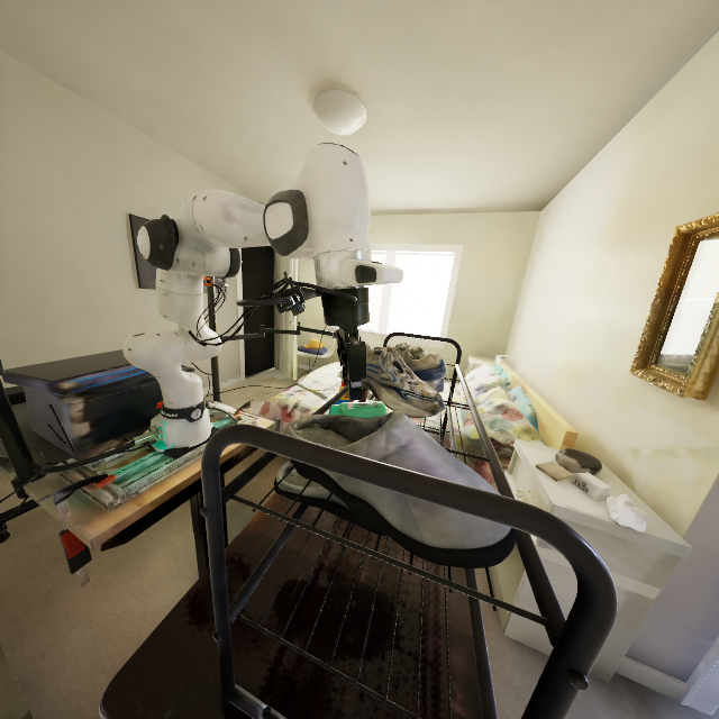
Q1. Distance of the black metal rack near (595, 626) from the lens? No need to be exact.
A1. 13 cm

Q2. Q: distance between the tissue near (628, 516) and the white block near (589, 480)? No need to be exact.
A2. 16 cm

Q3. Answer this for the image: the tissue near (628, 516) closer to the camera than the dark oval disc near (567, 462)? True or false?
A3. True

